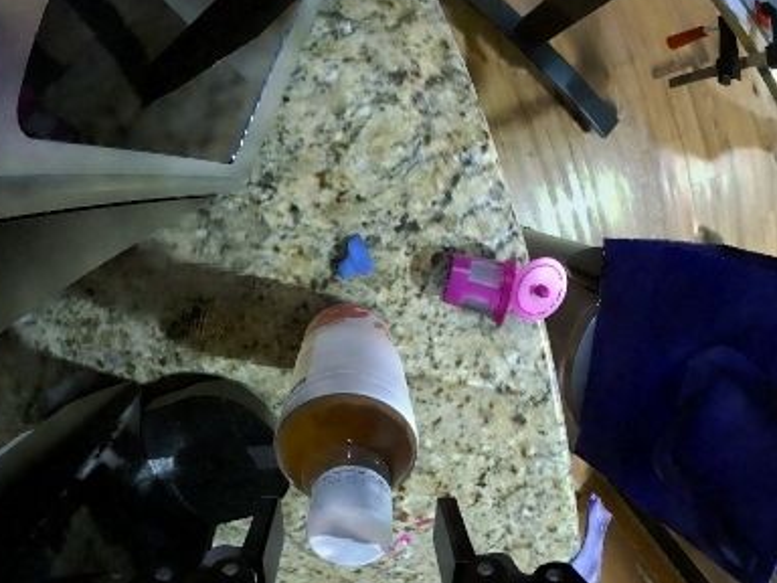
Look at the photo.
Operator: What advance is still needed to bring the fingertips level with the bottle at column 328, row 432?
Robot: About 0.8 in
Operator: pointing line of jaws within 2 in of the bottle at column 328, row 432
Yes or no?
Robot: Yes
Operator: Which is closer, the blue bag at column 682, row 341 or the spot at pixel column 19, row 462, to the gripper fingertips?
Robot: The spot at pixel column 19, row 462
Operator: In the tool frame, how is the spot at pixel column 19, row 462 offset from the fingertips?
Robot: 8.4 in left, 1.3 in down and 2.1 in forward
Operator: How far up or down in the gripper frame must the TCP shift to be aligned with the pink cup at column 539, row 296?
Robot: 2.1 in up
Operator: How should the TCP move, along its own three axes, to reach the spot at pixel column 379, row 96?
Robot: 0.6 in right, 7.8 in up and 6.8 in forward
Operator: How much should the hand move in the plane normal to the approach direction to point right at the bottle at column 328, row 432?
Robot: 0.4 in left and 1.0 in up
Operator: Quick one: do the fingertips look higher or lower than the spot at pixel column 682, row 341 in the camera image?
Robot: Lower
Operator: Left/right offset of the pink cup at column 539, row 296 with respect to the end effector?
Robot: 5.4 in right
